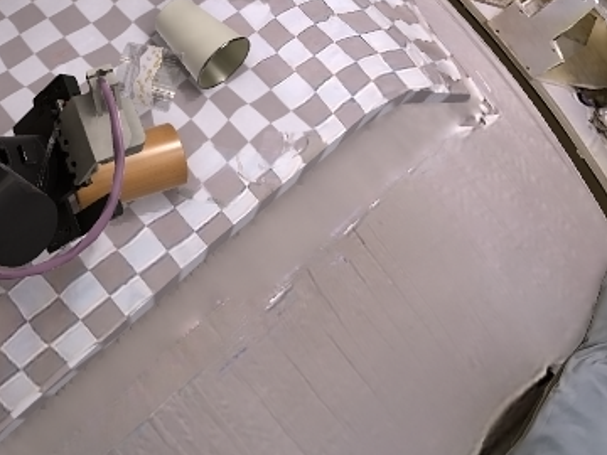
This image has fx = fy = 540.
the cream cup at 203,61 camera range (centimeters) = 59.3
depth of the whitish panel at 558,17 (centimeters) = 77.8
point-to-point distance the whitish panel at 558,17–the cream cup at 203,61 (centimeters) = 58.4
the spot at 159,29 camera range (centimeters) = 62.1
